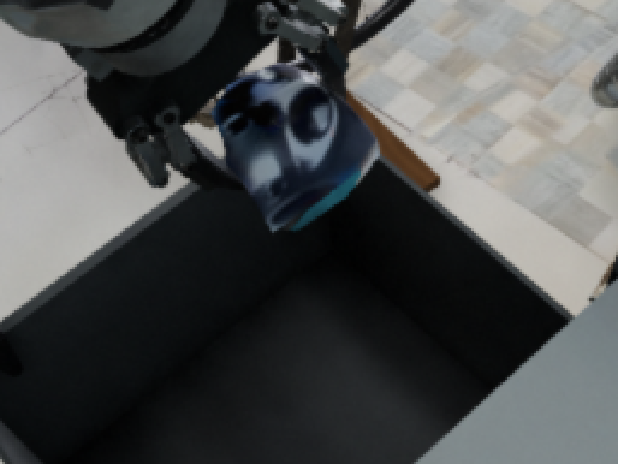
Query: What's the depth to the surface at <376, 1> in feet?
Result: 5.4
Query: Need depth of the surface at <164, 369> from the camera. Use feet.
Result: 2.2
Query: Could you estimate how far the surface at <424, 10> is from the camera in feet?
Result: 5.3
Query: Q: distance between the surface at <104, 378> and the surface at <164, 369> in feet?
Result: 0.2
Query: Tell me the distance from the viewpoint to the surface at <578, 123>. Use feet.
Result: 4.8
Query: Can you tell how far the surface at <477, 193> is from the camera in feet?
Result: 4.6
